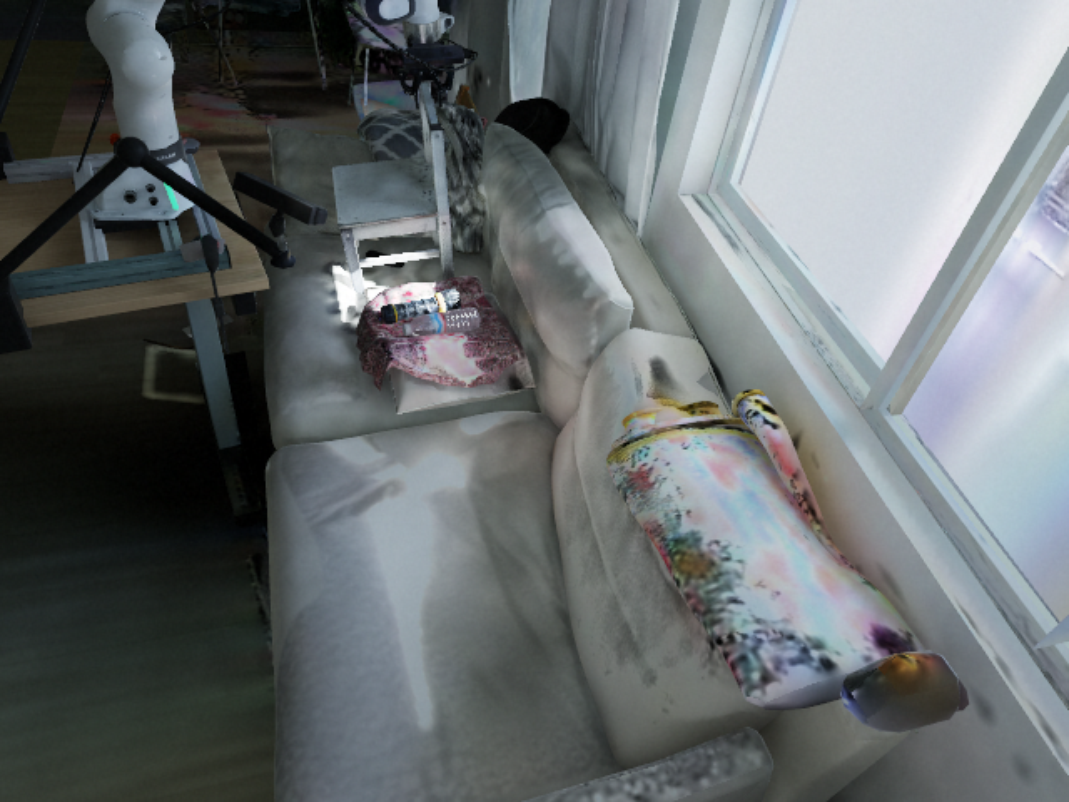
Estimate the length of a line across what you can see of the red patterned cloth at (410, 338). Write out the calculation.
True span ~ 37.6 cm
Edges: (356, 346), (504, 326)
Span in the image = sqrt((504 - 356)**2 + (346 - 326)**2) = 149 px
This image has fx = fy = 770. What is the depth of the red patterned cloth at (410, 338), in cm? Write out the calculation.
Depth = focal length * true span / span in the image = 770 * 37.6 / 149 = 194.3 cm
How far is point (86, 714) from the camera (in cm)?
172.5
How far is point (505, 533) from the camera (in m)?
1.650
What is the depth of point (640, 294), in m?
1.866
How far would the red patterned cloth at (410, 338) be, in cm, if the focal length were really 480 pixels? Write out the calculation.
Depth = focal length * true span / span in the image = 480 * 37.6 / 149 = 121.1 cm
